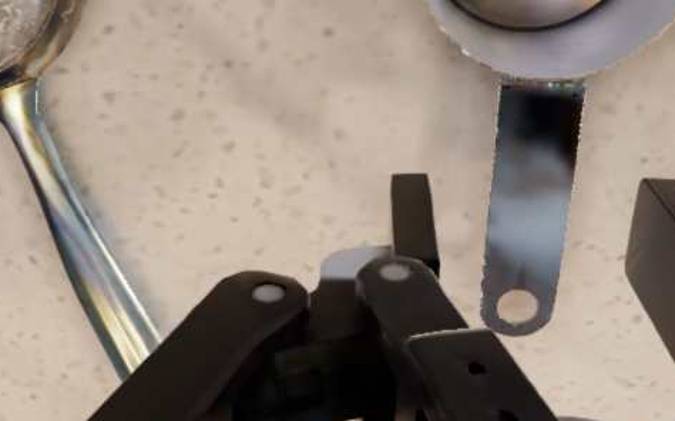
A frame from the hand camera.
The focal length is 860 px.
how far away is pixel <32, 167> from the camera in this shot
(1) 206 millimeters
(2) 54 millimeters
(3) 105 millimeters
(4) 28 millimeters
Answer: (1) 206 millimeters
What's the distance from my viewpoint to pixel <145, 115>?
(1) 135 millimeters
(2) 205 millimeters
Answer: (2) 205 millimeters
which is nearer, pixel <494, 357> or pixel <348, 34>
(1) pixel <494, 357>
(2) pixel <348, 34>
Answer: (1) pixel <494, 357>
Camera distance of pixel <51, 394>?
(1) 242 millimeters
(2) 506 millimeters
Answer: (1) 242 millimeters
Give me the depth of pixel <571, 353>.
(1) 356 millimeters
(2) 542 millimeters
(3) 825 millimeters
(4) 234 millimeters
Answer: (4) 234 millimeters
How far off is pixel <620, 77> from whoever took this picture?
(1) 392 millimeters
(2) 199 millimeters
Answer: (2) 199 millimeters
